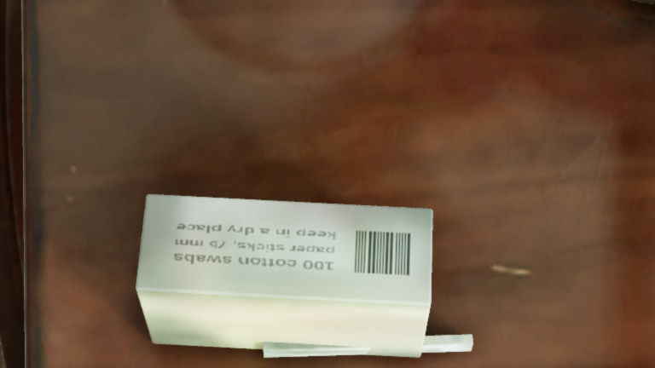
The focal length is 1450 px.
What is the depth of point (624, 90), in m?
0.603
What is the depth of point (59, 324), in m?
0.557
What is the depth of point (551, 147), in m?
0.591
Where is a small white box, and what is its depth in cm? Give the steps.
Position in the image: (249, 295)
Edges: (137, 272), (431, 287)
Size in the image = sqrt((431 - 137)**2 + (287 - 272)**2) = 294 px
Physical size ~ 10.2 cm
Distance from the camera = focal length * physical size / size in the image = 1450 * 10.2 / 294 = 50.3 cm
